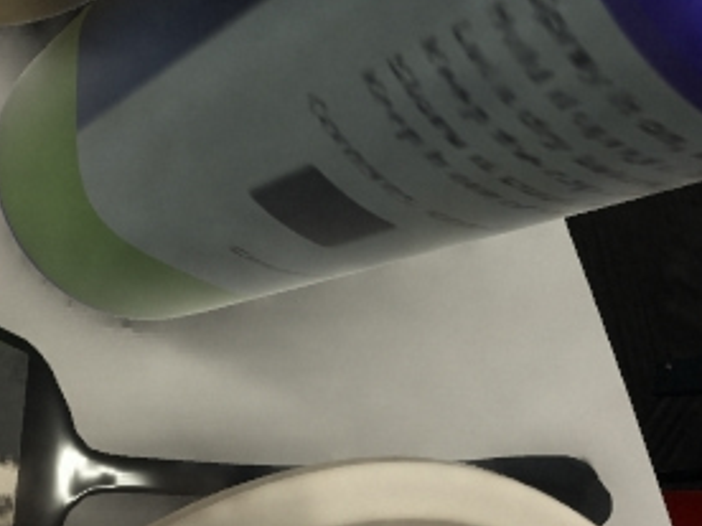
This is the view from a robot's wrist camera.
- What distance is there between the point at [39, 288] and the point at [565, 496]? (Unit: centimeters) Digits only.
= 11.8
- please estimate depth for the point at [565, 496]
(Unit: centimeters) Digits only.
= 23.9
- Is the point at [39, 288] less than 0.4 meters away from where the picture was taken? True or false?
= True.
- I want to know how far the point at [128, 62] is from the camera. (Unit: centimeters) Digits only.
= 13.6
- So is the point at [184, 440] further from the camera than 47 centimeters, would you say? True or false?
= False.
